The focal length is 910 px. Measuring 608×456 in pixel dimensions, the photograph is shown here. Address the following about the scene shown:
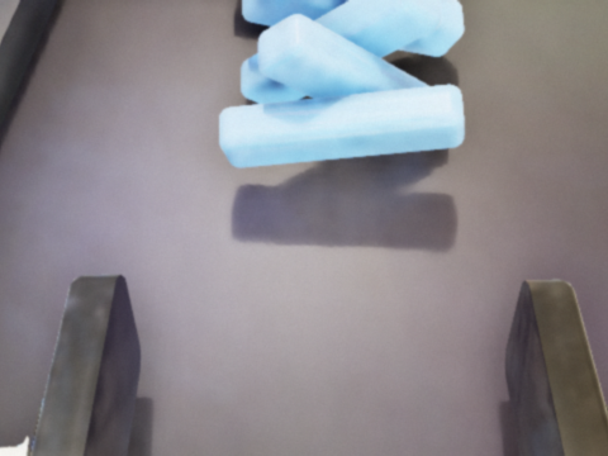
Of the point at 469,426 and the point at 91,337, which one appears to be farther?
the point at 469,426

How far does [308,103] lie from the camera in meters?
0.15

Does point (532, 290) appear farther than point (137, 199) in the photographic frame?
No

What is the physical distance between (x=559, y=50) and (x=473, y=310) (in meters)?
0.06

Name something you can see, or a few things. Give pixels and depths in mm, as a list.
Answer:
- light blue bars (373, 115): 144 mm

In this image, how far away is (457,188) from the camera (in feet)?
0.54

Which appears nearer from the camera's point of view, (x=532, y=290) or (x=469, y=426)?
(x=532, y=290)

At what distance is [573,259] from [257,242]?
5.6cm

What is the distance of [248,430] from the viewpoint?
0.15 metres

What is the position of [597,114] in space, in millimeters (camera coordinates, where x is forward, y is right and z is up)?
(171, 55, 21)

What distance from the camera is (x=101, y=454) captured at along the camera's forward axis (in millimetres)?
117

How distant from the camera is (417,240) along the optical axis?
162mm

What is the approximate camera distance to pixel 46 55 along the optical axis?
0.18 meters

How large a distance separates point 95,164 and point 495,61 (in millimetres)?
79

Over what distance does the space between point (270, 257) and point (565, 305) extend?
0.185ft

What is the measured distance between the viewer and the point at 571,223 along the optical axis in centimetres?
16.2

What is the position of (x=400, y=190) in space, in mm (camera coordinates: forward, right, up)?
(165, 18, 7)

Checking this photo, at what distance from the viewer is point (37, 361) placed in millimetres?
154
